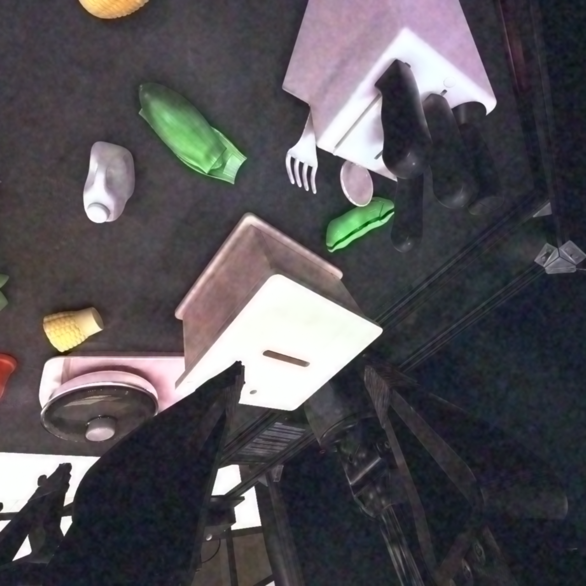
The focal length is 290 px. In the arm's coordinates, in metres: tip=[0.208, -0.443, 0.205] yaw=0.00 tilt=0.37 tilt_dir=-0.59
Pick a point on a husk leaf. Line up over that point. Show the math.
Husk leaf: pixel (178, 122)
Spot straight below the gripper: (239, 210)
Offset right in the image ≈ -0.038 m
Offset up in the image ≈ 0.080 m
Image right, in the arm's axes = (cos(yaw), sin(yaw)) = (cos(0.00), sin(0.00)) = (1.000, 0.000)
Image up, in the arm's axes = (-sin(yaw), cos(yaw)) = (0.000, 1.000)
Move = offset right · image right + offset up · image up = -0.038 · (1.000, 0.000) + 0.080 · (0.000, 1.000) = (-0.038, 0.080) m
Goal = tip + move = (0.208, -0.443) + (-0.038, 0.080) = (0.170, -0.363) m
Length of the move = √((-0.038)² + 0.080²) = 0.089 m
Lined up before moving (within 0.02 m)? 0.089 ≥ 0.02, so no
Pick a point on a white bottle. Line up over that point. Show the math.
White bottle: pixel (111, 184)
Spot straight below the gripper: (239, 210)
Offset right in the image ≈ -0.089 m
Offset up in the image ≈ 0.051 m
Image right, in the arm's axes = (cos(yaw), sin(yaw)) = (cos(0.00), sin(0.00)) = (1.000, 0.000)
Image up, in the arm's axes = (-sin(yaw), cos(yaw)) = (0.000, 1.000)
Move = offset right · image right + offset up · image up = -0.089 · (1.000, 0.000) + 0.051 · (0.000, 1.000) = (-0.089, 0.051) m
Goal = tip + move = (0.208, -0.443) + (-0.089, 0.051) = (0.119, -0.392) m
Length of the move = √((-0.089)² + 0.051²) = 0.103 m
Lined up before moving (within 0.02 m)? 0.103 ≥ 0.02, so no
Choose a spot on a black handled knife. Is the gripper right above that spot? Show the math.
Black handled knife: pixel (406, 154)
Spot straight below the gripper: (239, 210)
Offset right in the image ≈ 0.042 m
Offset up in the image ≈ 0.092 m
Image right, in the arm's axes = (cos(yaw), sin(yaw)) = (cos(0.00), sin(0.00)) = (1.000, 0.000)
Image up, in the arm's axes = (-sin(yaw), cos(yaw)) = (0.000, 1.000)
Move = offset right · image right + offset up · image up = 0.042 · (1.000, 0.000) + 0.092 · (0.000, 1.000) = (0.042, 0.092) m
Goal = tip + move = (0.208, -0.443) + (0.042, 0.092) = (0.250, -0.351) m
Length of the move = √(0.042² + 0.092²) = 0.101 m
Lined up (within 0.02 m)? 0.101 ≥ 0.02, so no
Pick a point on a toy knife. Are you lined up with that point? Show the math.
Toy knife: pixel (405, 199)
Spot straight below the gripper: (239, 210)
Offset right in the image ≈ 0.084 m
Offset up in the image ≈ 0.052 m
Image right, in the arm's axes = (cos(yaw), sin(yaw)) = (cos(0.00), sin(0.00)) = (1.000, 0.000)
Image up, in the arm's axes = (-sin(yaw), cos(yaw)) = (0.000, 1.000)
Move = offset right · image right + offset up · image up = 0.084 · (1.000, 0.000) + 0.052 · (0.000, 1.000) = (0.084, 0.052) m
Goal = tip + move = (0.208, -0.443) + (0.084, 0.052) = (0.292, -0.391) m
Length of the move = √(0.084² + 0.052²) = 0.099 m
Lined up (within 0.02 m)? 0.099 ≥ 0.02, so no
